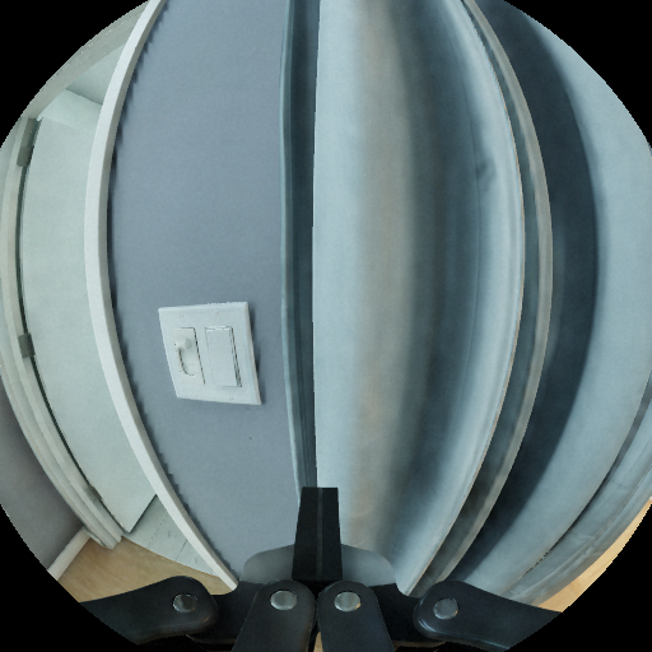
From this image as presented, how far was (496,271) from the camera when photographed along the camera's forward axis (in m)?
0.100

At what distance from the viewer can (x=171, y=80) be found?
0.580 feet

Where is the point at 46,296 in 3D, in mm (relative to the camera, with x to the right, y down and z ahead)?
(-1106, -118, 568)

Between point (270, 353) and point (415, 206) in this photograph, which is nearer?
point (415, 206)

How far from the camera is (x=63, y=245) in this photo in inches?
24.68

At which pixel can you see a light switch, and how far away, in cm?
[220,376], 25.5 cm

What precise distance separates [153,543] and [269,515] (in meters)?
1.248

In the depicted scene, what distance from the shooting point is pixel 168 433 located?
29.6 cm

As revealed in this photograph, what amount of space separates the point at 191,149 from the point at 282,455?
0.374 m

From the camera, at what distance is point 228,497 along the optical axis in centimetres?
32.1

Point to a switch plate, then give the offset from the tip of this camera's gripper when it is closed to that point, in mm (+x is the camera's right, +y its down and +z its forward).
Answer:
[198,373], offset (-141, -8, 185)

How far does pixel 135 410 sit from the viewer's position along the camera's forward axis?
0.941 ft

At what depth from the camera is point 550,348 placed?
0.623 ft

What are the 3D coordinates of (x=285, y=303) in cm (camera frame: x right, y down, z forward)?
(-2.6, -1.4, 16.2)

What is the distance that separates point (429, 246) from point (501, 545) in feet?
1.220

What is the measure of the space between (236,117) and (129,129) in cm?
17.3

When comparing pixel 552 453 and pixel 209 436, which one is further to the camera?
pixel 209 436

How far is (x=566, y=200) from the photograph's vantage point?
0.469 feet

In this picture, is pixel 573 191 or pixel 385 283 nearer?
pixel 385 283
